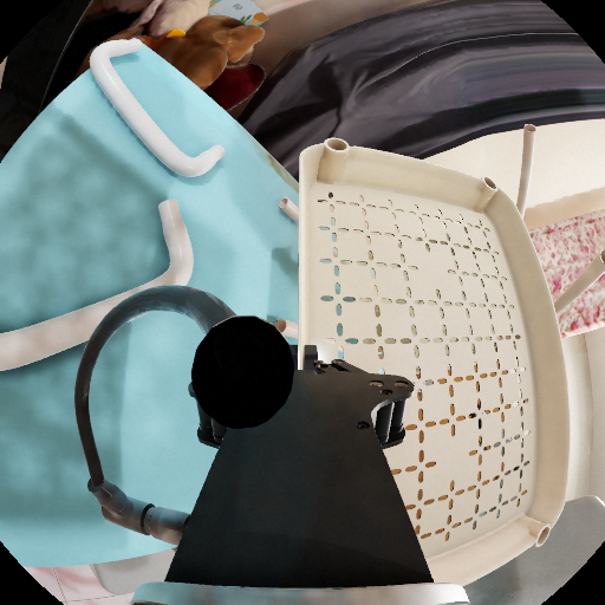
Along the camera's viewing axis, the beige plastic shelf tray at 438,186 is 24 centimetres out.
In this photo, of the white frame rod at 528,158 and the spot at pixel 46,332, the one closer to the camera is the spot at pixel 46,332.
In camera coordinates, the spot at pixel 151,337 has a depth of 18 centimetres.
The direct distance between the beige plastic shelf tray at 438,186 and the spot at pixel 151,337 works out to 31 centimetres.
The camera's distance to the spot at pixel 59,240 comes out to 12 centimetres.
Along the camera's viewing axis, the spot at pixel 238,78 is 43 centimetres out.
